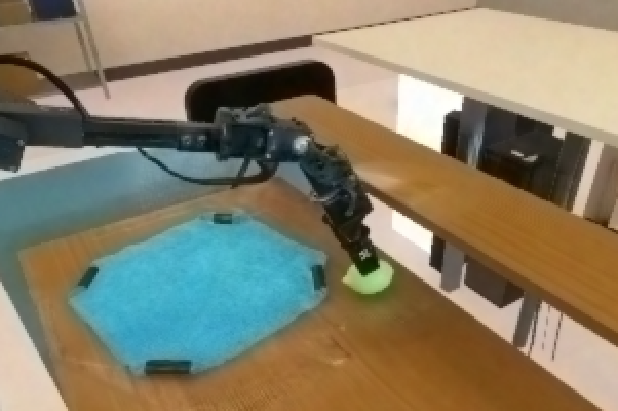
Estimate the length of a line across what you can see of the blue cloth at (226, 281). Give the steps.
True size ≈ 29.1 cm
Edge pixels: (100, 336), (308, 246)
Size in the image = √((308 − 100)² + (336 − 246)²) = 227 px
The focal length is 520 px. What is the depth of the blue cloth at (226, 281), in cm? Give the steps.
Depth = focal length × true size / size in the image = 520 × 29.1 / 227 = 66.7 cm
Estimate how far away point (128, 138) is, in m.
0.447
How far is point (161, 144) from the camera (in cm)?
45.8
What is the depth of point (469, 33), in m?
1.807
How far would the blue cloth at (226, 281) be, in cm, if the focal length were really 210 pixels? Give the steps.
Depth = focal length × true size / size in the image = 210 × 29.1 / 227 = 26.9 cm
